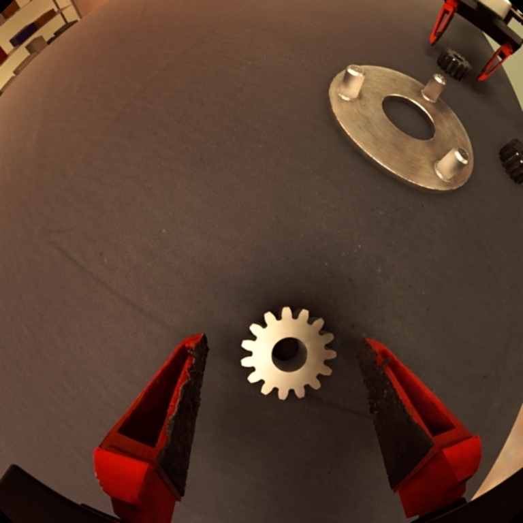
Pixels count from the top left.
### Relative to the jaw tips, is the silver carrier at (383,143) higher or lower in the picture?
The silver carrier at (383,143) is higher in the picture.

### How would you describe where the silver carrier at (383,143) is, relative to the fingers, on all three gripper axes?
7.2 cm right, 9.9 cm up and 8.1 cm forward, relative to the hand.

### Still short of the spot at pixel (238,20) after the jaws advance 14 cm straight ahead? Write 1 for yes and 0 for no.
1

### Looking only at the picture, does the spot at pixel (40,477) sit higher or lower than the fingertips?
The spot at pixel (40,477) is lower in the picture.

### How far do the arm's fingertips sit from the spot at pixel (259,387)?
Close to 3.8 cm.

